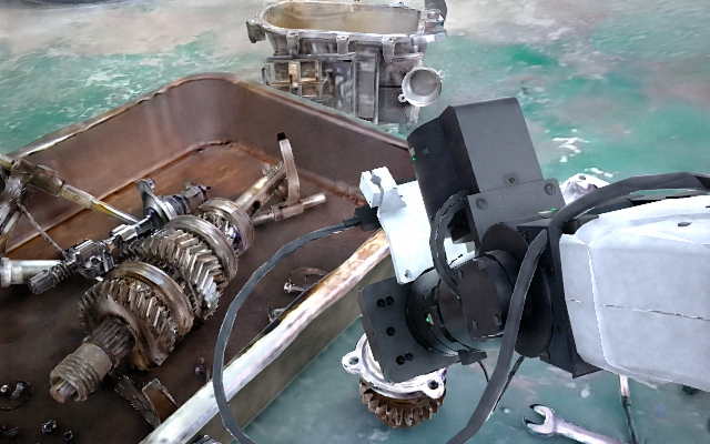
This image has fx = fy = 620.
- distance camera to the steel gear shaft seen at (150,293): 546 millimetres
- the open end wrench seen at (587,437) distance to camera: 530 millimetres
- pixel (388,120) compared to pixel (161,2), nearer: Pixel (388,120)
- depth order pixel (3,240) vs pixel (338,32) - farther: Pixel (338,32)
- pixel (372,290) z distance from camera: 399 millimetres
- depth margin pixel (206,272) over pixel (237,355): 108 millimetres
